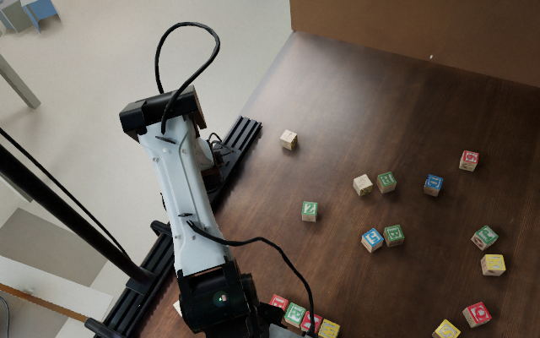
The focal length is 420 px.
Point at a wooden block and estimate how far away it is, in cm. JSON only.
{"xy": [497, 269], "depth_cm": 75.8}
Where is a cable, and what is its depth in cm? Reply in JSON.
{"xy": [92, 216], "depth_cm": 66.2}
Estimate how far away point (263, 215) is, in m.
0.903
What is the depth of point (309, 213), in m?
0.860
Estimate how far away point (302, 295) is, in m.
0.801
